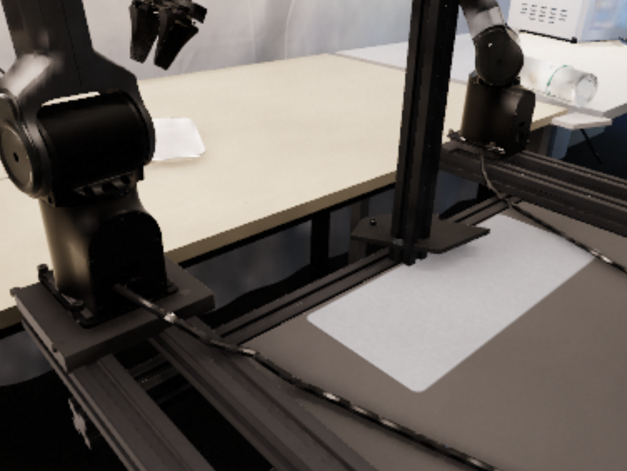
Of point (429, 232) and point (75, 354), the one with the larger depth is point (429, 232).
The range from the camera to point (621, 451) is 0.39 m.
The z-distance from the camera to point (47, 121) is 0.39 m.
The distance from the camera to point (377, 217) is 0.64 m.
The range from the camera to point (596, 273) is 0.59 m.
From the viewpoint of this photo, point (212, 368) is 0.42 m away.
